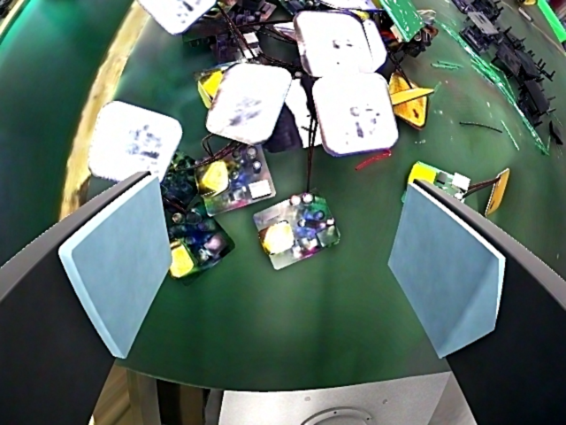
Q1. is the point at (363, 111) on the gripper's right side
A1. yes

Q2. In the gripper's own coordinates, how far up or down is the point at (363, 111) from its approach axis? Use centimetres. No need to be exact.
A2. up 3 centimetres

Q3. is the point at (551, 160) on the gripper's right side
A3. yes

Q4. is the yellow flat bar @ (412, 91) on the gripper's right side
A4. yes

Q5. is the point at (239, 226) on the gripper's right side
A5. no

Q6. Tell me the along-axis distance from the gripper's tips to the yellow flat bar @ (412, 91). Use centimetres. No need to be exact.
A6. 10 centimetres

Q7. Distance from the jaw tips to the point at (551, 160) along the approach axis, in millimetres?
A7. 135 millimetres

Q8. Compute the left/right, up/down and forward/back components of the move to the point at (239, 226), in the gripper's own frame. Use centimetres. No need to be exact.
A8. left 3 centimetres, down 5 centimetres, forward 9 centimetres

